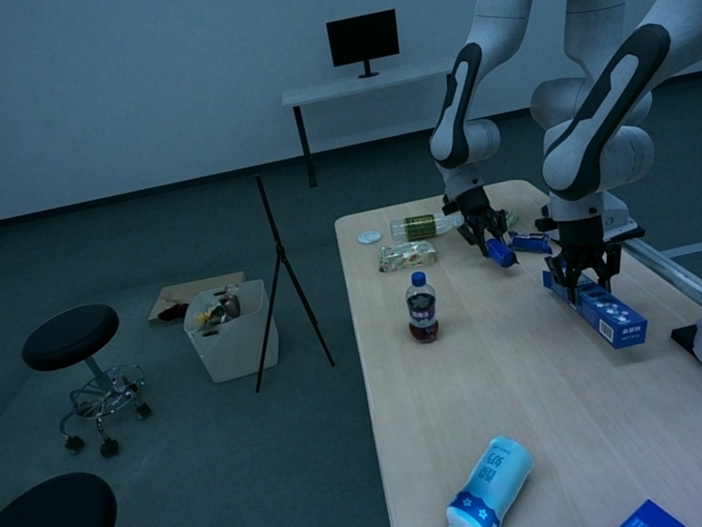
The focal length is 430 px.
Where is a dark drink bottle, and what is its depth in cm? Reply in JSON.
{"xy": [425, 297], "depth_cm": 85.0}
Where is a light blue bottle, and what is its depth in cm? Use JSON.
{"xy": [495, 498], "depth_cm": 56.3}
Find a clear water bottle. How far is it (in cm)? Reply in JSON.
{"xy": [407, 225], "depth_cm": 126.0}
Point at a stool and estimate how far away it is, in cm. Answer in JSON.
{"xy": [45, 352], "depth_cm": 143.0}
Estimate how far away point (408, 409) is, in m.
0.774
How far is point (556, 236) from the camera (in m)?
1.126
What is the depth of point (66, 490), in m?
1.028
